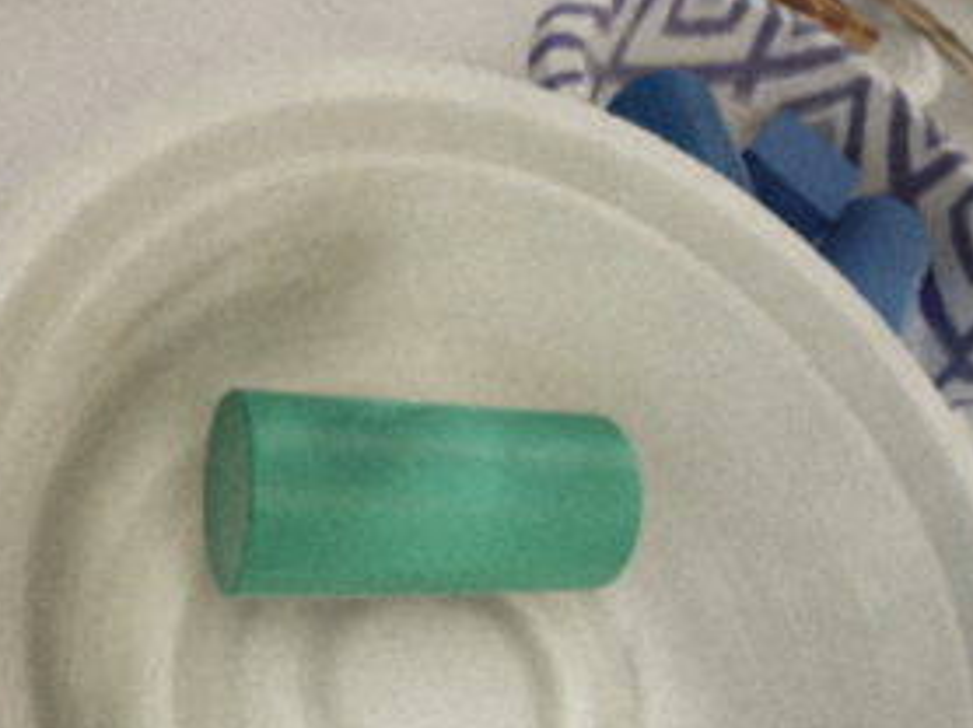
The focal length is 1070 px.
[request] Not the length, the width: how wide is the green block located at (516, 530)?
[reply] Looks like 2.8 centimeters.
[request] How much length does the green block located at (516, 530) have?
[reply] About 6.4 centimeters, I think.
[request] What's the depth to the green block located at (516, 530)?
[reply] Somewhere near 14.7 centimeters.
